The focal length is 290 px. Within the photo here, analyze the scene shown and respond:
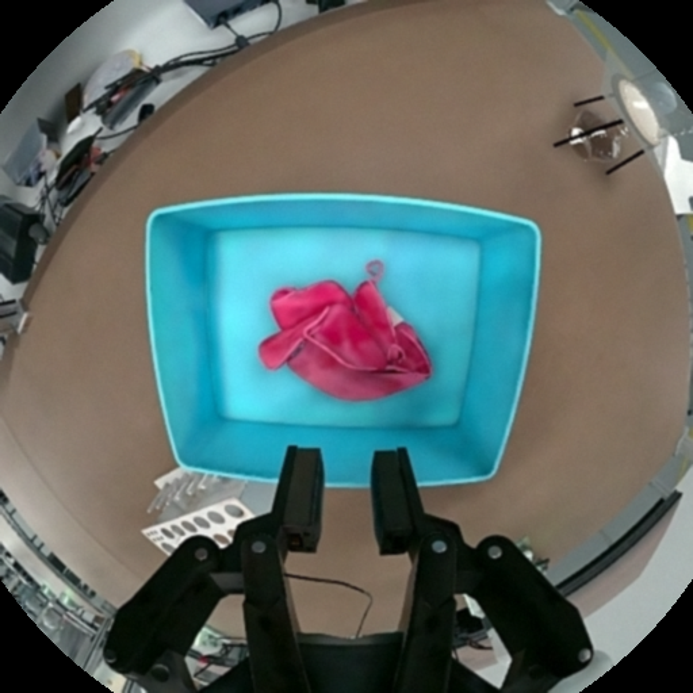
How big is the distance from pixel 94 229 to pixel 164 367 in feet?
0.855

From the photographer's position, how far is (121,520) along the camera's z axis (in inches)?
16.14

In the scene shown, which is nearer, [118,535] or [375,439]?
[375,439]

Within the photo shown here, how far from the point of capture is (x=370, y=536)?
15.37 inches

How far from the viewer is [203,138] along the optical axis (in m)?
0.243

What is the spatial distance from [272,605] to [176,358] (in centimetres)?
24.3

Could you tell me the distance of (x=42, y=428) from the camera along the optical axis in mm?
355

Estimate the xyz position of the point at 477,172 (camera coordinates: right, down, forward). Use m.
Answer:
(0.146, -0.194, 0.257)

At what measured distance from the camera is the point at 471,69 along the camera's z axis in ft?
0.707

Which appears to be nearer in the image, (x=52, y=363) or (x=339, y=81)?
(x=339, y=81)

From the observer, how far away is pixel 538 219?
0.268m

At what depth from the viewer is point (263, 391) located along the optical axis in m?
0.319

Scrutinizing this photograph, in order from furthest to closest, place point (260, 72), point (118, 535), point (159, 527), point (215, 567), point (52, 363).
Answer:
1. point (118, 535)
2. point (52, 363)
3. point (159, 527)
4. point (260, 72)
5. point (215, 567)

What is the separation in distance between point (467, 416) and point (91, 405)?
560mm

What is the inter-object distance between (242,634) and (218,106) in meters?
1.296

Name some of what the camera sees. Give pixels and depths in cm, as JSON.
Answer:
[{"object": "pink rag", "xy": [351, 358], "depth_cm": 27.9}]

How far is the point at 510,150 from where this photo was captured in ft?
0.809

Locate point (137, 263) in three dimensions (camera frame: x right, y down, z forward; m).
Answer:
(-0.259, -0.103, 0.280)
